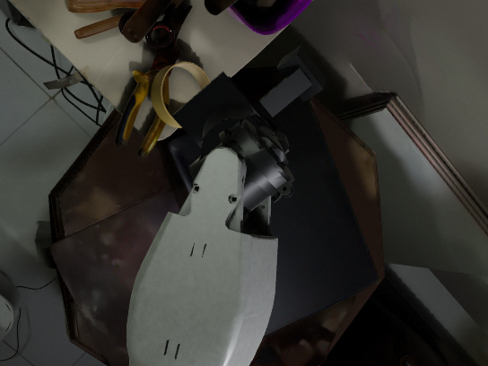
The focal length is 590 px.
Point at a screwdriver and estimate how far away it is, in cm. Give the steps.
Pixel: (147, 11)
Edges: (137, 10), (154, 24)
Apparent span = √((154 − 137)² + (24 − 10)²) = 22 px
Actual span ≈ 2.6 cm
Distance = focal length × actual span ÷ apparent span = 590 × 2.6 ÷ 22 = 69.7 cm
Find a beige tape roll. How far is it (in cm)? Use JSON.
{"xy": [155, 100], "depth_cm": 75.0}
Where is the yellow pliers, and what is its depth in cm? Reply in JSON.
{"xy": [127, 117], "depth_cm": 75.8}
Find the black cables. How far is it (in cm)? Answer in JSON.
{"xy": [68, 74], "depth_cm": 139.5}
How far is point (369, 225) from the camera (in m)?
1.023
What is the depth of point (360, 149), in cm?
100.9
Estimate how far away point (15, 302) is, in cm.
124.7
